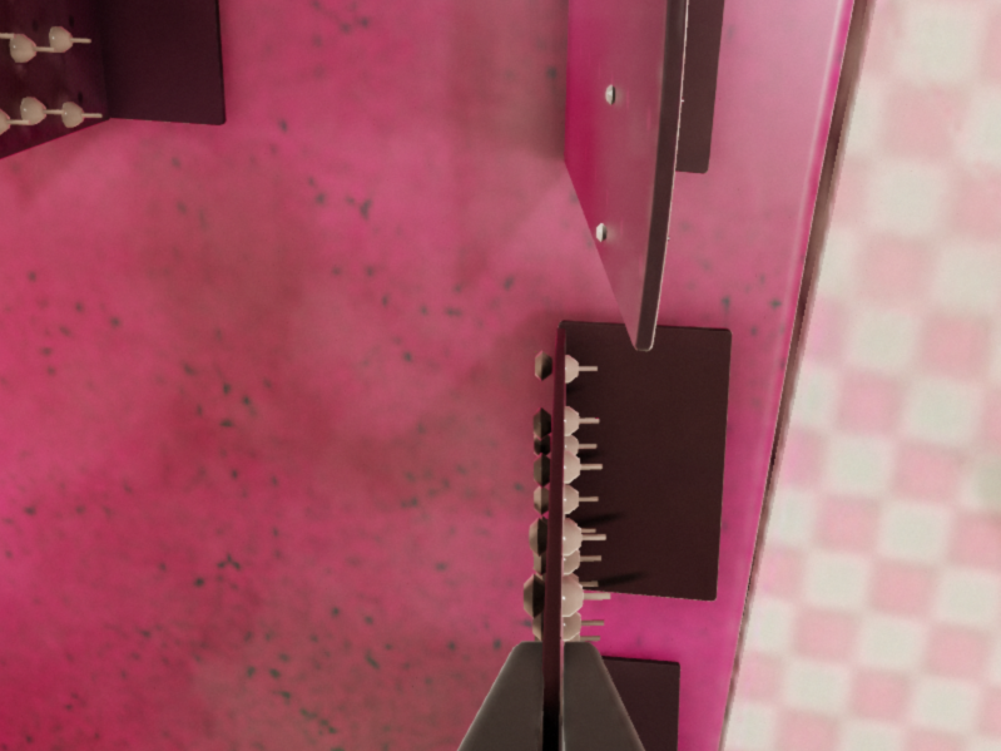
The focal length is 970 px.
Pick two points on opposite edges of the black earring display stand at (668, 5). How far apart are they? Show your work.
Actual size ≈ 2.9 cm
Opposite edges: (568, 2), (723, 7)
Apparent size = √((723 - 568)² + (7 - 2)²) = 155 px
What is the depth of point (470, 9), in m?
0.185
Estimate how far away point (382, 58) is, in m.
0.190
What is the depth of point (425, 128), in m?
0.193
